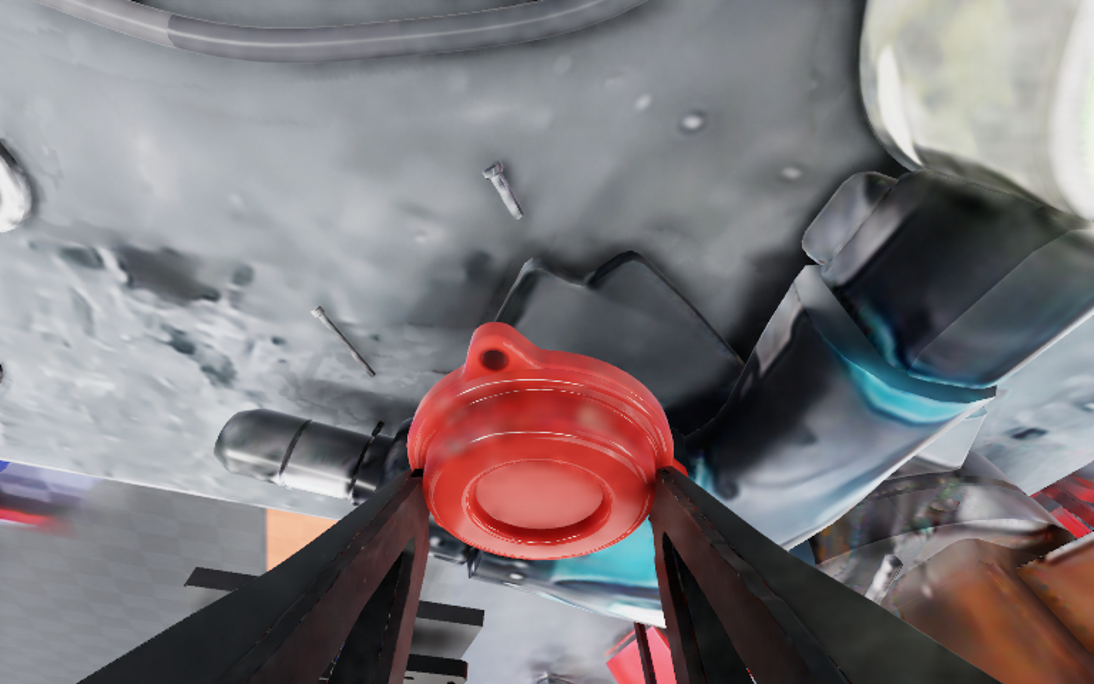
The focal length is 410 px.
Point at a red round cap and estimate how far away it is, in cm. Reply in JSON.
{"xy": [499, 472], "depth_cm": 8.5}
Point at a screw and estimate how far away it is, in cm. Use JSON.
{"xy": [495, 171], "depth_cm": 12.5}
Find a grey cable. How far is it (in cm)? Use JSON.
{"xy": [315, 42], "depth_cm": 10.5}
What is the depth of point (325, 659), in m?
0.050
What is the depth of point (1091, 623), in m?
0.152
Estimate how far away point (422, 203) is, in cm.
13.7
